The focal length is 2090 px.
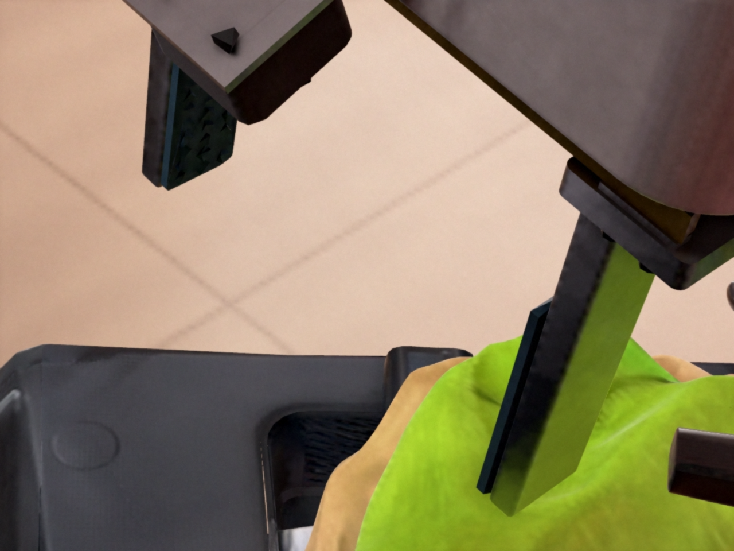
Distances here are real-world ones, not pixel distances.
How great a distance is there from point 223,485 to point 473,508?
171 millimetres

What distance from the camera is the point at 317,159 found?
7.003 feet

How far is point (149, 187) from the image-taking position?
207.3 cm

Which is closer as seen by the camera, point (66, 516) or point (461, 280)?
point (66, 516)

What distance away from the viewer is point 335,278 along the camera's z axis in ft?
6.583

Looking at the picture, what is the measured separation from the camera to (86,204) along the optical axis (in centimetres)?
204.3

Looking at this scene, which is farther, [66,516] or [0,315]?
[0,315]

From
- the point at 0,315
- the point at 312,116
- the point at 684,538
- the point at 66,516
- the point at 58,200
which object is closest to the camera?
the point at 684,538

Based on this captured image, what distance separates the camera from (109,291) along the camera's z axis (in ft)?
6.424

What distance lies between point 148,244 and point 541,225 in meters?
0.397

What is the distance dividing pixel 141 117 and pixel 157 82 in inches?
68.62

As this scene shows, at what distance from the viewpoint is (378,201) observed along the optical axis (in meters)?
2.097

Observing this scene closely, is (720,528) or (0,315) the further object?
(0,315)

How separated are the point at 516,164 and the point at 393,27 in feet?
0.833

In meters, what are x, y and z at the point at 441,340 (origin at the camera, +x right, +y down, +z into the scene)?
(0.070, 0.061, 1.961)

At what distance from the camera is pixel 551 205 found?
2124mm

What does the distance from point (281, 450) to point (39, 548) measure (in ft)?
0.283

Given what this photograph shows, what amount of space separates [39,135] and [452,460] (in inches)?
68.04

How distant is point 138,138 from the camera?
2.126 metres

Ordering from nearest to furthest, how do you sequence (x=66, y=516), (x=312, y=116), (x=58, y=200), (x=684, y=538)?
(x=684, y=538)
(x=66, y=516)
(x=58, y=200)
(x=312, y=116)

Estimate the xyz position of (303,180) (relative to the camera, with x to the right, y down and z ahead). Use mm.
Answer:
(-65, -96, 2107)

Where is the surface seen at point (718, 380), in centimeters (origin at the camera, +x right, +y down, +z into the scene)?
(7.8, 2.3, 46.0)

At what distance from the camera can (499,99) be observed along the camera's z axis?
2.243 meters
